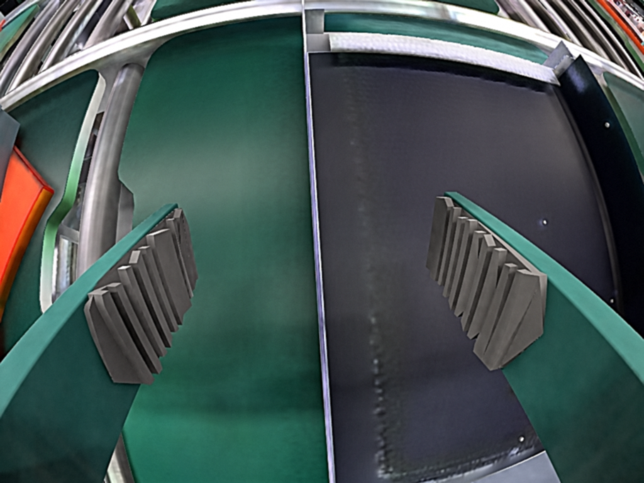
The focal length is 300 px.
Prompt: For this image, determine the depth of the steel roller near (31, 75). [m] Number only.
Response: 0.305

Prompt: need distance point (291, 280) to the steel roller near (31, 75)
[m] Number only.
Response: 0.659

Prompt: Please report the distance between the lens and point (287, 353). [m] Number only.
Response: 0.174

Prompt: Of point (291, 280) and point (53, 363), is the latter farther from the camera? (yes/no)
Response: No.

